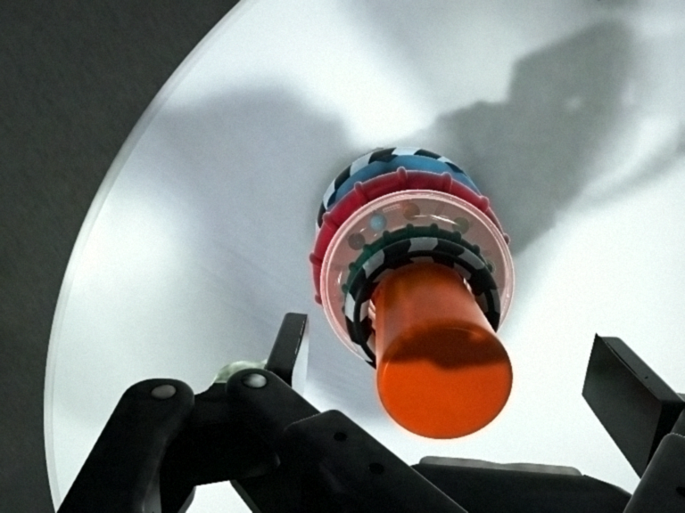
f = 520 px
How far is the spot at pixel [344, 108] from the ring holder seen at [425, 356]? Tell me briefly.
Somewhere around 20.5 cm.
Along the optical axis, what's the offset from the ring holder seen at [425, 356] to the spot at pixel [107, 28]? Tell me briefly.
115.3 cm, approximately.
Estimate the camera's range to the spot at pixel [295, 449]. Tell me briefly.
Maybe 9.2 cm.
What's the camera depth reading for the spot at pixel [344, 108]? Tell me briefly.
Depth: 31.7 cm.
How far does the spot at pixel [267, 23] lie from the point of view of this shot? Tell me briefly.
The depth is 30.5 cm.
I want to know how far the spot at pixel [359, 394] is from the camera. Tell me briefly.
It's 37.5 cm away.
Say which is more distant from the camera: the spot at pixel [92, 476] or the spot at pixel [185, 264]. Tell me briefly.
The spot at pixel [185, 264].
